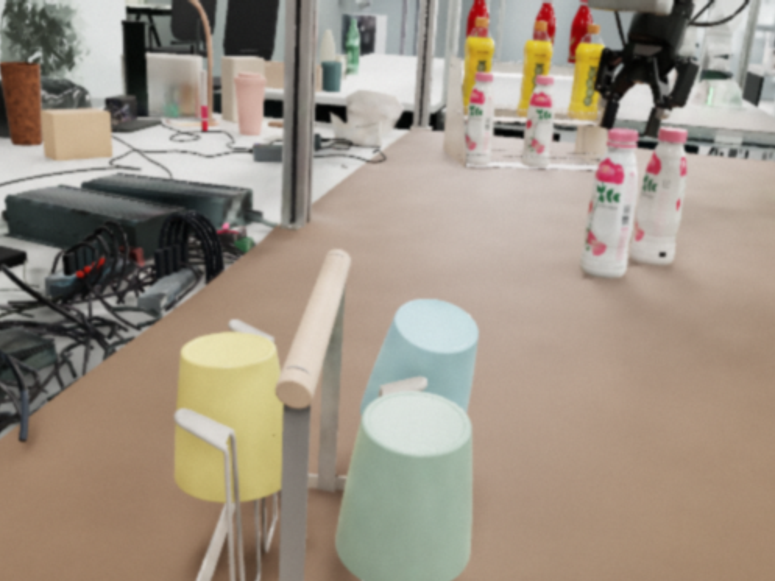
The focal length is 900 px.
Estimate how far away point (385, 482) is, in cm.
43.8
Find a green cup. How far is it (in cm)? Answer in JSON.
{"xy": [390, 522], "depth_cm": 44.6}
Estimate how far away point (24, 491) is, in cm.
67.1
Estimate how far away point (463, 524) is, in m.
0.464
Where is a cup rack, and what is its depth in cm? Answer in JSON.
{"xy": [309, 341], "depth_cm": 45.6}
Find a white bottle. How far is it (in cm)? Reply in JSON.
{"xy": [666, 154], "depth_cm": 130.2}
